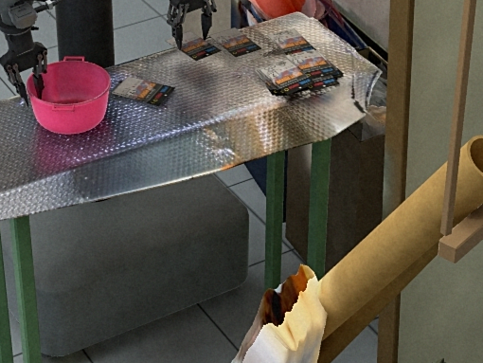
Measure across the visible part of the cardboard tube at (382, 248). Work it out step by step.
Actual size ≈ 7.8 cm
Opposite edges: (368, 234), (403, 271)
Apparent size = sqrt((403 - 368)^2 + (271 - 234)^2) = 51 px
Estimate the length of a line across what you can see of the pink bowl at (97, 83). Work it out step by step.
Actual size ≈ 15.3 cm
Opposite edges: (29, 95), (107, 95)
Apparent size = 107 - 29 = 78 px
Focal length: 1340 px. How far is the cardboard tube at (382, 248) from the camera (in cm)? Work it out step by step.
Depth = focal length * actual size / apparent size = 1340 * 7.8 / 51 = 204.9 cm
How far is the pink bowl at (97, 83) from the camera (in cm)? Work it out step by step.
Depth = focal length * actual size / apparent size = 1340 * 15.3 / 78 = 262.8 cm
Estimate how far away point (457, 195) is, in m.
1.933
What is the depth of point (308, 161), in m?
3.253
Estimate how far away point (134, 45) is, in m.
4.386
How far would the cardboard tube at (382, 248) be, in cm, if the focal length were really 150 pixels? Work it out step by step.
Depth = focal length * actual size / apparent size = 150 * 7.8 / 51 = 22.9 cm
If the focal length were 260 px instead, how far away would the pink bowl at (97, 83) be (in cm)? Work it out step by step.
Depth = focal length * actual size / apparent size = 260 * 15.3 / 78 = 51.0 cm
